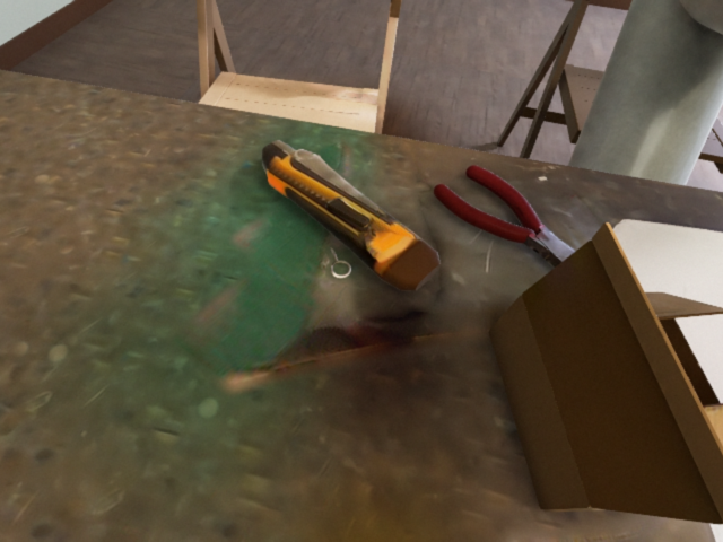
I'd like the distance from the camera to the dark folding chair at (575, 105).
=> 93.4cm
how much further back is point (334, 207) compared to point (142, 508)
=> 7.9cm
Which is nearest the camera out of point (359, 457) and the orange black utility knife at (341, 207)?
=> Point (359, 457)
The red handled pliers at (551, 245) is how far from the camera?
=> 25.4cm
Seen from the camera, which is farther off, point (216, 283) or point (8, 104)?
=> Point (8, 104)
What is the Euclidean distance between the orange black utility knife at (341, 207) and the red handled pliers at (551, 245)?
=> 13.9cm
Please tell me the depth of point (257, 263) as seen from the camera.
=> 23.7cm
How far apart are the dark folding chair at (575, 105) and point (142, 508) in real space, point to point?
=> 110.1cm
